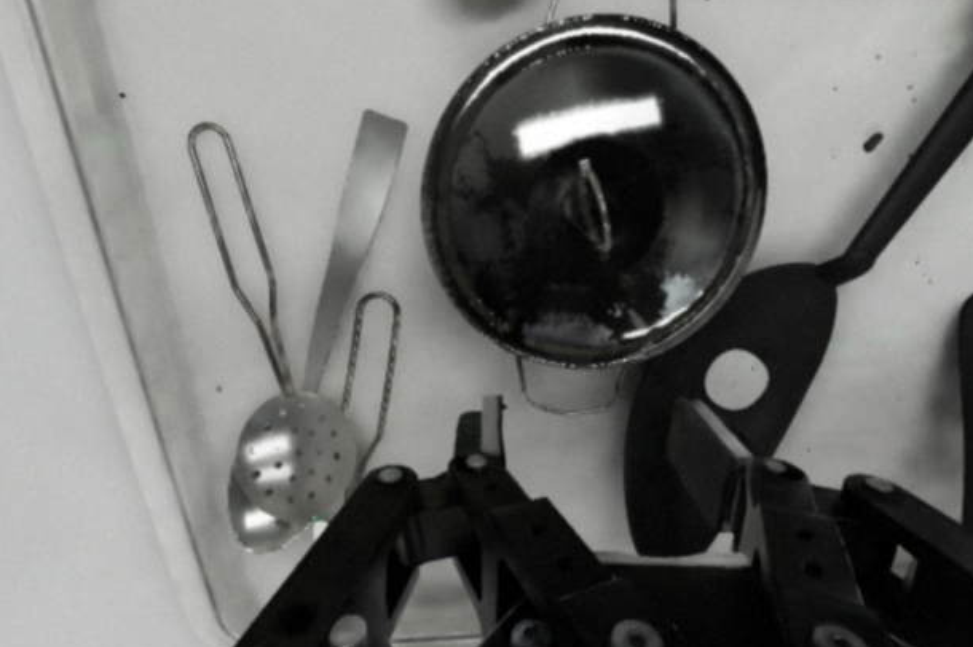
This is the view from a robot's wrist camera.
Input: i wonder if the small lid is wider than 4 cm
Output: Yes.
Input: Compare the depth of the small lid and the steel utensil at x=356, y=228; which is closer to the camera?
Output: small lid
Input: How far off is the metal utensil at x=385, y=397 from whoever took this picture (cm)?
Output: 21.2
